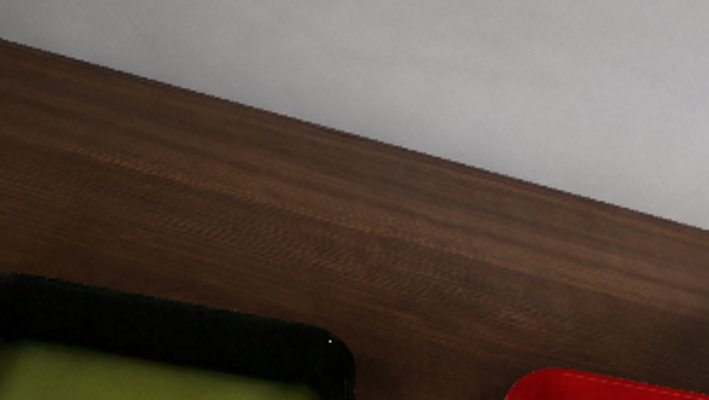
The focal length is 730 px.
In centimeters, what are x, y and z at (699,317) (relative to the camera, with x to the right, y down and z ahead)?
(25.8, 8.8, 53.8)

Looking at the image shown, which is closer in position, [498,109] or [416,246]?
[416,246]

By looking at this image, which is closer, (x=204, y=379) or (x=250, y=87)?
(x=204, y=379)

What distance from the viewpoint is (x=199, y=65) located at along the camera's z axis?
2.114 ft

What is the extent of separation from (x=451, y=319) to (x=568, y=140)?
24.5 cm

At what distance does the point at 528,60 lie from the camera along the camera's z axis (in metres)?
0.61

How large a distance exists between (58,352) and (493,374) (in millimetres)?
241

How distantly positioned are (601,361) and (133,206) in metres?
0.32

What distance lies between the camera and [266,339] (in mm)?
367

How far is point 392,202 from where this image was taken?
1.887 ft

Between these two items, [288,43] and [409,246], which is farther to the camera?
[288,43]

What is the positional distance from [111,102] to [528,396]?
0.40 meters

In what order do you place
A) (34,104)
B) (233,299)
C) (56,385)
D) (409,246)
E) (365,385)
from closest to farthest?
(56,385)
(365,385)
(233,299)
(409,246)
(34,104)

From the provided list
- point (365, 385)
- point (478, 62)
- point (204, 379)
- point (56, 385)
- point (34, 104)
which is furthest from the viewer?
point (478, 62)

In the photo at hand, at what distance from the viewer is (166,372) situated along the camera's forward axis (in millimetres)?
366

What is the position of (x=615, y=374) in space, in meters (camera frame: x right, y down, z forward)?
(0.167, 0.112, 0.459)

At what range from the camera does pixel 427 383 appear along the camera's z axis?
415mm

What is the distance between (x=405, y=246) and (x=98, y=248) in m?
0.21

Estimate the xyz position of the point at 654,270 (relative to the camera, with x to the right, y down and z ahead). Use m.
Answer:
(0.241, 0.057, 0.580)

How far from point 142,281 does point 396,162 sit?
0.879 ft

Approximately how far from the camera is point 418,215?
1.862ft

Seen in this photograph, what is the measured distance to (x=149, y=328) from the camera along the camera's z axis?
0.36 metres

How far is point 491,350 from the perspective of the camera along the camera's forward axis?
17.81 inches
